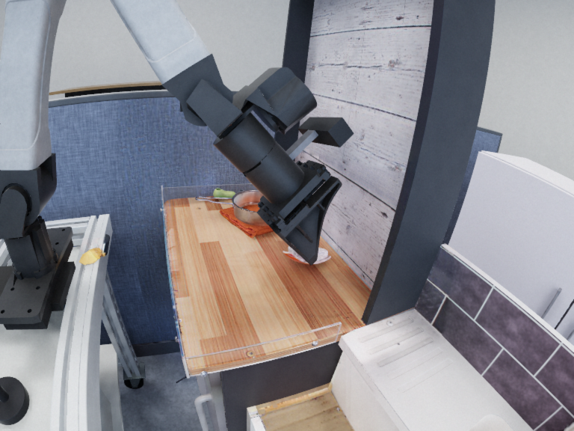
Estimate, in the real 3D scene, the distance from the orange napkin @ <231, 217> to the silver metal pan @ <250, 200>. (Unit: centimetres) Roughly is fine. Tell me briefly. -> Somewhere around 7 cm.
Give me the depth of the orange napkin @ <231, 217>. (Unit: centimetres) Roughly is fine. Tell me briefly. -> It's 51 cm away.
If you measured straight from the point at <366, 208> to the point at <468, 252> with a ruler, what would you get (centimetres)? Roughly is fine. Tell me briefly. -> 62 cm or so.
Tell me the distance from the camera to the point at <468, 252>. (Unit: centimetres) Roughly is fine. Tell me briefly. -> The depth is 79 cm.
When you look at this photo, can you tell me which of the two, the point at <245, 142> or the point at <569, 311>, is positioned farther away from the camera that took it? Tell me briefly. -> the point at <569, 311>
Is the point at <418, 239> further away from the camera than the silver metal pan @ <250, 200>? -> No.
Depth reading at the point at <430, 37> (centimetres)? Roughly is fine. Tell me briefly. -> Looks like 20 cm.
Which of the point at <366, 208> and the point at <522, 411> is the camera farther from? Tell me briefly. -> the point at <366, 208>
